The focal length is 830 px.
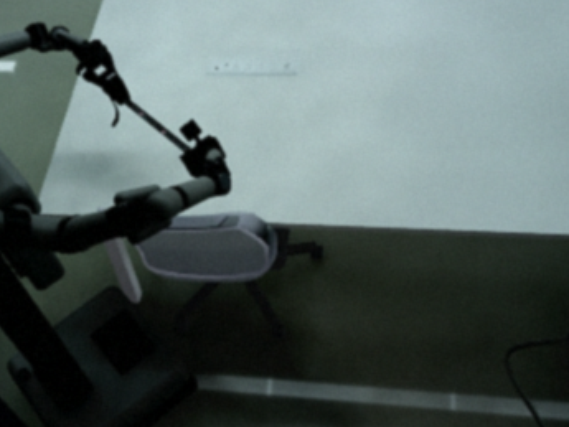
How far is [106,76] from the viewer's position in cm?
229.8

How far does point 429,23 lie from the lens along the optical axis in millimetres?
2758

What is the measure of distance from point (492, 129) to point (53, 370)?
150.4cm

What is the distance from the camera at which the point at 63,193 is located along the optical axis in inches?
98.50

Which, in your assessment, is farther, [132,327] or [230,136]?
[132,327]

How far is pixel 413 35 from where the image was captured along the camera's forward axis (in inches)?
107.71

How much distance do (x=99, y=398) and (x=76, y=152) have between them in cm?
80.3

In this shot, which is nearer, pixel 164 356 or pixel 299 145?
pixel 299 145

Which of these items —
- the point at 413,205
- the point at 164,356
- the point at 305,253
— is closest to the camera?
the point at 413,205

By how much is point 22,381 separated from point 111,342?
1.058 feet

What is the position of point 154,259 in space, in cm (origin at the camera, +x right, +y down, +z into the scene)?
(-40.2, 14.2, 254.5)

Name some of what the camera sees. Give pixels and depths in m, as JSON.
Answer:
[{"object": "chair", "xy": [208, 259], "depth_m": 2.494}]

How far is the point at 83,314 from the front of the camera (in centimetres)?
286.4

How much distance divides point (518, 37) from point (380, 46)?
42.9 cm

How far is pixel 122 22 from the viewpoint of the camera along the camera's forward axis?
2.91 m

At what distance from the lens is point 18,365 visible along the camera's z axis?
9.098 ft

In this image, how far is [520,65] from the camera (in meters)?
2.62

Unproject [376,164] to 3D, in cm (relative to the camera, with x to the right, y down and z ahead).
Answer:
(26.8, -14.5, 245.7)
